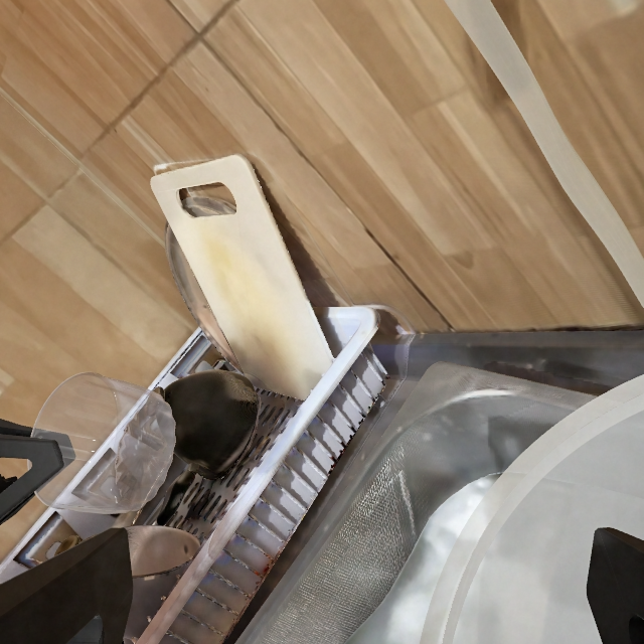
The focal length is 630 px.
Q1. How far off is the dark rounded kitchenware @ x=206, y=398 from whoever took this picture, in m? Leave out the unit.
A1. 0.706

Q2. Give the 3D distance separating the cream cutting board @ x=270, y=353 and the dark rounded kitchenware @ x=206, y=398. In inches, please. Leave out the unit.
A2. 3.5

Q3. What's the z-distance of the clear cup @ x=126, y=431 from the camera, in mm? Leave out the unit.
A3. 341

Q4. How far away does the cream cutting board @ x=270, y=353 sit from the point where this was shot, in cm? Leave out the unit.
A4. 72.7

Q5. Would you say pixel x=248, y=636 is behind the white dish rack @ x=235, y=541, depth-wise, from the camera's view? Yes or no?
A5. no

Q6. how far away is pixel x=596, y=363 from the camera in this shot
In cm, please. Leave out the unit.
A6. 47.7

